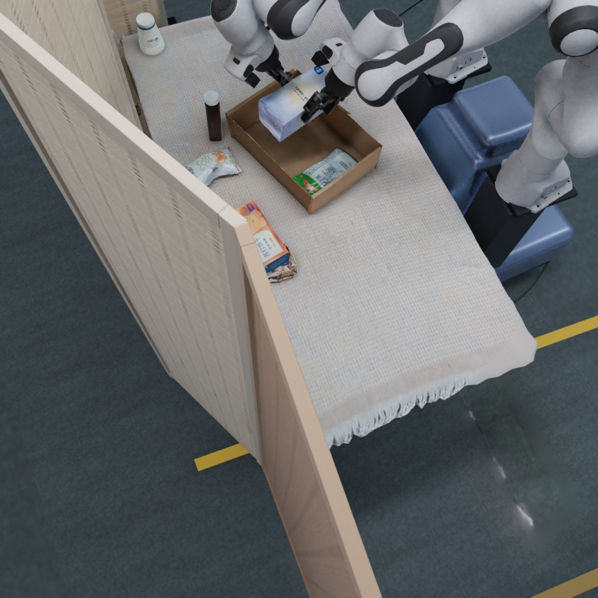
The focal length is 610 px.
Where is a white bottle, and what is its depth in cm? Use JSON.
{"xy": [156, 42], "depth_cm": 186.6}
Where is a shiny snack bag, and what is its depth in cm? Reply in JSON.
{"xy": [284, 273], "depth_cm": 160.5}
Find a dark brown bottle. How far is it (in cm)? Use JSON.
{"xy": [215, 136], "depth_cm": 176.0}
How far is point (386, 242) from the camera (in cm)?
167.2
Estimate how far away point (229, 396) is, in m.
1.50
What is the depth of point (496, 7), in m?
1.15
